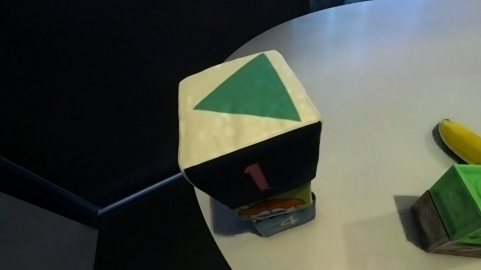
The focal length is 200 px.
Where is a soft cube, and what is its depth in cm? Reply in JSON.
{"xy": [264, 105], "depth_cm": 11.1}
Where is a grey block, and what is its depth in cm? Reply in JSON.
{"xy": [438, 245], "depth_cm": 21.4}
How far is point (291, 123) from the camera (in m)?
0.102
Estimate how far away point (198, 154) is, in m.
0.103
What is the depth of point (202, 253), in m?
0.952
